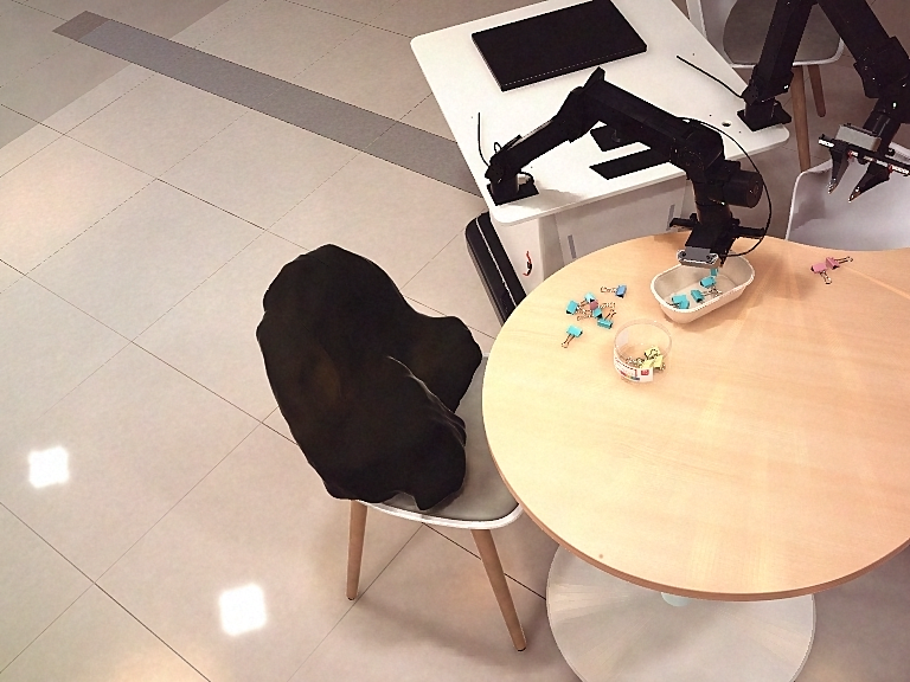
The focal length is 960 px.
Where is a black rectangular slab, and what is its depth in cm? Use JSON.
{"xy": [564, 49], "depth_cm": 239.5}
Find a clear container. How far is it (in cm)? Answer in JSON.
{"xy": [636, 370], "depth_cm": 165.4}
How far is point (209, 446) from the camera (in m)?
2.721
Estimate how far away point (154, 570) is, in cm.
246.9
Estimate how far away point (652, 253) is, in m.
1.905
